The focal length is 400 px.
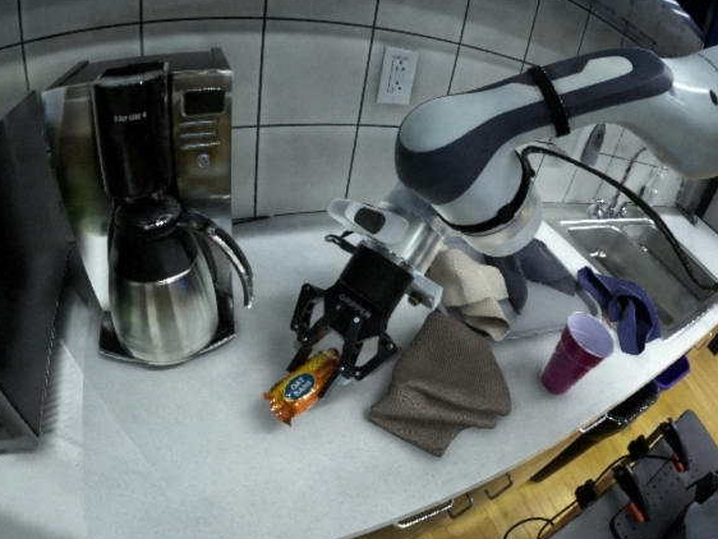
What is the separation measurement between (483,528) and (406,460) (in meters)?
1.02

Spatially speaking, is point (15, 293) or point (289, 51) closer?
point (15, 293)

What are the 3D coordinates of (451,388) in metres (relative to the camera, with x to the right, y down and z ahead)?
(0.126, 0.156, 0.506)

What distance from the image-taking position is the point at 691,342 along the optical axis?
2.575 feet

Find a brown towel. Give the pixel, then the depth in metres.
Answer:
(456,381), 0.539 metres

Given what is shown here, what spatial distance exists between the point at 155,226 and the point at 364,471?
1.217ft

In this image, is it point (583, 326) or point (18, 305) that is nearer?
point (18, 305)

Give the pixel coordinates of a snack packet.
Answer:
(305, 385)

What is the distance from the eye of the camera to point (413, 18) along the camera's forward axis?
2.171ft

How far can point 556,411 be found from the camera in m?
0.55

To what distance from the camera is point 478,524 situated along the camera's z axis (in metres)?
1.15

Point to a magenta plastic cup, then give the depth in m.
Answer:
(584,328), 0.576 m

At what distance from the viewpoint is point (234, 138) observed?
2.233 feet

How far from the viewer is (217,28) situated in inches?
21.33

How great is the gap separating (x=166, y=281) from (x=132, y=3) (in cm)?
45.0

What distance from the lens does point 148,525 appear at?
0.32m

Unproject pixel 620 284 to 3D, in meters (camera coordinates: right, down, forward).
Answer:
(0.646, 0.024, 0.844)

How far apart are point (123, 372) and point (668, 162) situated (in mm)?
664

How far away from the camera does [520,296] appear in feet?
2.37

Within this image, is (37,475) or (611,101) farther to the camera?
(37,475)

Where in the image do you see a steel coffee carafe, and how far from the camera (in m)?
[146, 266], 0.401 m
